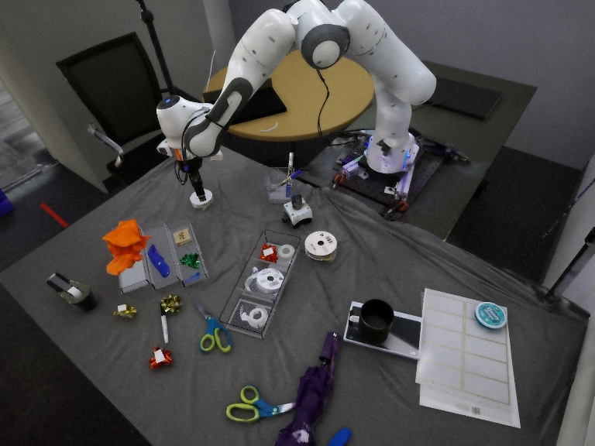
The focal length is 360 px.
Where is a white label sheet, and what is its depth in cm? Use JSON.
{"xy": [445, 368], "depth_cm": 90.9}
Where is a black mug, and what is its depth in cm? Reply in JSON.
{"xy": [374, 310], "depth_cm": 95.3}
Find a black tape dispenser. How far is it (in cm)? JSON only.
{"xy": [65, 286], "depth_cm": 107.5}
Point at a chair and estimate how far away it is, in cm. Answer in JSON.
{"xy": [122, 83], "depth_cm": 199.4}
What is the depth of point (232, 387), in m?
0.909
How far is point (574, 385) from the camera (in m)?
0.860
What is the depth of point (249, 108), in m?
1.776
